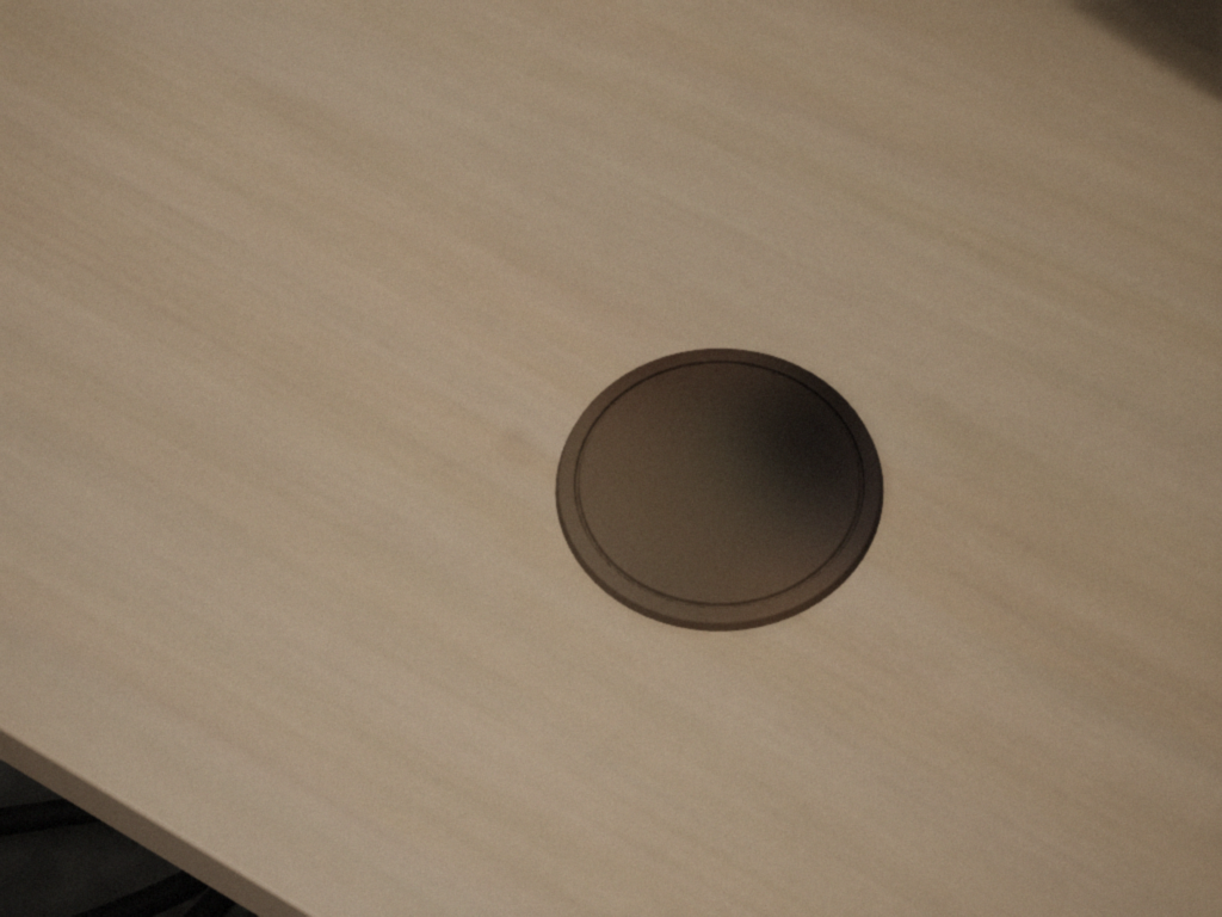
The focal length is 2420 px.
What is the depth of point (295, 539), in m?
0.358
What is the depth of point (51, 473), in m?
0.366
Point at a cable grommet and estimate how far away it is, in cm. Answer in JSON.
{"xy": [708, 447], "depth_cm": 36.1}
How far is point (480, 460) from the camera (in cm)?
36.4
